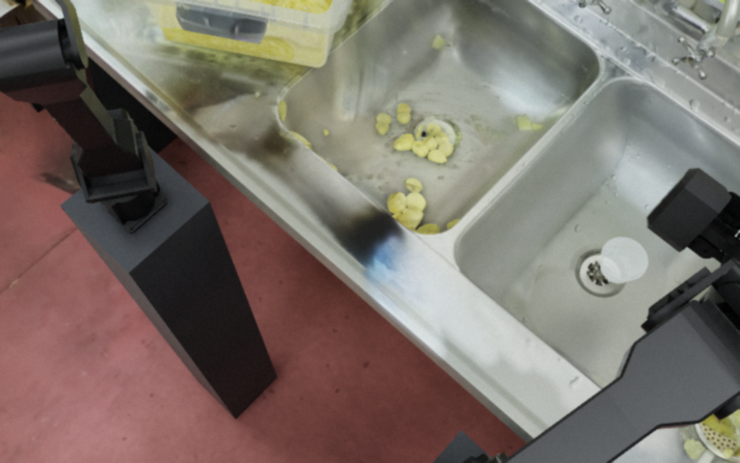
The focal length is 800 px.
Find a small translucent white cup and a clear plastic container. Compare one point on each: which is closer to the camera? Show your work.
Small translucent white cup: pixel (633, 263), depth ≈ 119.8 cm
Clear plastic container: pixel (232, 23), depth ≈ 102.0 cm
Depths: 102.0 < 119.8
Closer to the camera: clear plastic container
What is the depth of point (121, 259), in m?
1.029
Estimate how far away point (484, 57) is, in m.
1.349
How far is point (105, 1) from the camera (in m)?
1.200
